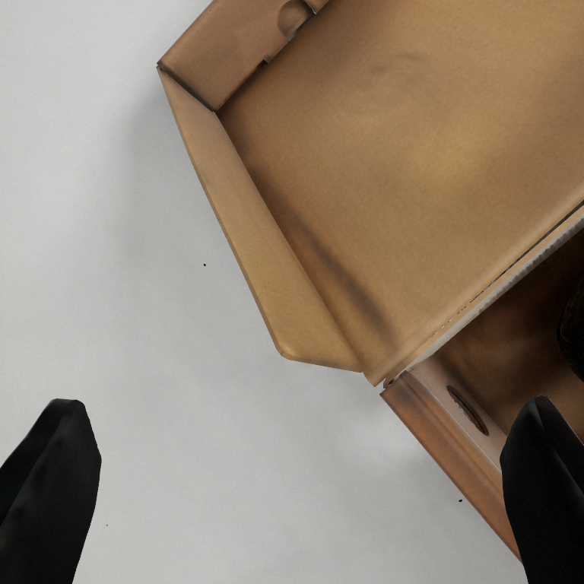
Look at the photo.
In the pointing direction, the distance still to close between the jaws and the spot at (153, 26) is 295 mm.
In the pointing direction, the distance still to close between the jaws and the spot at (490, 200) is 85 mm.
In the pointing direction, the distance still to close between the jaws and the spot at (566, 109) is 102 mm.
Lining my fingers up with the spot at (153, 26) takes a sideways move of 82 mm to the left.
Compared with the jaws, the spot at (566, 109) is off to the right.
